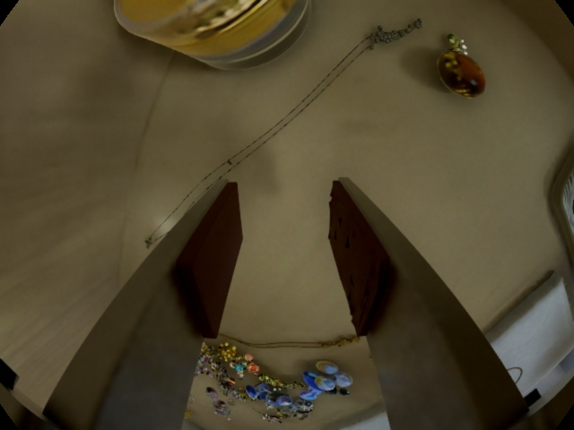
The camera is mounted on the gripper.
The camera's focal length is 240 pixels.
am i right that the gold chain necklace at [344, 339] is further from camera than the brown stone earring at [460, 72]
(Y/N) Y
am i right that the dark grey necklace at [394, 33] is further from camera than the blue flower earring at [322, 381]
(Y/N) N
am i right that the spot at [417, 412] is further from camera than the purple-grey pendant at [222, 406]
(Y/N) N
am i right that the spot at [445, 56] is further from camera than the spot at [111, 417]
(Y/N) Y
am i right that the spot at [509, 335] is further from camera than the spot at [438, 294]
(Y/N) Y
